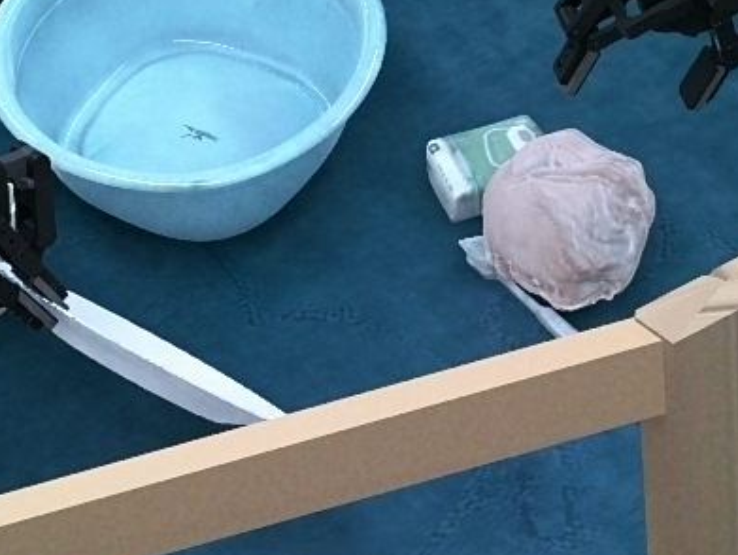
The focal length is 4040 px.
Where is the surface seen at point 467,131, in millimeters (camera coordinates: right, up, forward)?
(64, 95, 2631)

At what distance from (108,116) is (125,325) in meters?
0.240

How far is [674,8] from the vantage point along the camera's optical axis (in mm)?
2418

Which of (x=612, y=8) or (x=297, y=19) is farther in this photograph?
(x=297, y=19)

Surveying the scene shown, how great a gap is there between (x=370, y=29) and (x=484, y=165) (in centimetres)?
11.4

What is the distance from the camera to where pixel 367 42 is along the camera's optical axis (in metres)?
2.594

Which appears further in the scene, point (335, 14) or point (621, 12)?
point (335, 14)

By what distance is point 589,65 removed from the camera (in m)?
2.445

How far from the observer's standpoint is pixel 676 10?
7.939ft

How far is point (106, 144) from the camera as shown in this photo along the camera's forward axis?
2.678 m

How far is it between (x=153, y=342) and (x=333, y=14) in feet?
0.958

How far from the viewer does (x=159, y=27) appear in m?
2.732

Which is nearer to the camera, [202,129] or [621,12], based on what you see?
[621,12]

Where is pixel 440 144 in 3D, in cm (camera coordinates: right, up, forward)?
(4.7, 8.6, 262.2)

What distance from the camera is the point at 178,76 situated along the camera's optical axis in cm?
271.5

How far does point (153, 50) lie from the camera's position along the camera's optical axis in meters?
2.734

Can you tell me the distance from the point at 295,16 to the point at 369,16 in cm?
10.1
